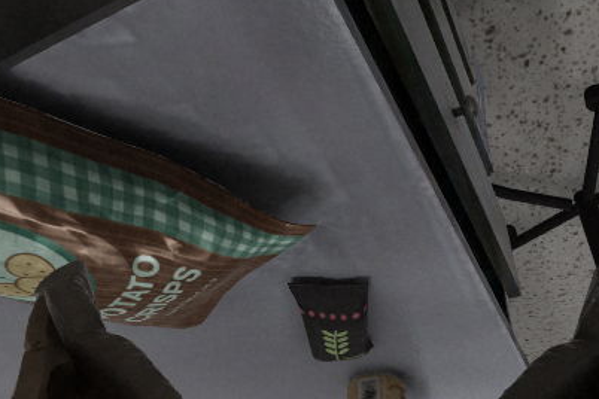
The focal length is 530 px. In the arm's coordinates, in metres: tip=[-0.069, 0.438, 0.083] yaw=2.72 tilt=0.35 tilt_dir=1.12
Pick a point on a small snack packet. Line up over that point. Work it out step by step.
Small snack packet: pixel (333, 325)
Going straight down, the gripper lands at: (347, 38)
Error right in the picture ≈ -0.013 m
Error up in the picture ≈ -0.271 m
Picture right, in the arm's axes = (cos(yaw), sin(yaw)) = (cos(2.72), sin(2.72)) = (-0.912, 0.409)
Picture up, in the arm's axes = (-sin(yaw), cos(yaw)) = (-0.409, -0.912)
Move = error right × picture right + error up × picture up = -0.013 × (-0.912, 0.409) + (-0.271) × (-0.409, -0.912) = (0.123, 0.242) m
Target = tip + move = (-0.069, 0.438) + (0.123, 0.242) = (0.054, 0.680) m
Distance to move = √(0.123² + 0.242²) = 0.271 m
Lined up before moving (within 0.02 m)? 0.271 ≥ 0.02, so no
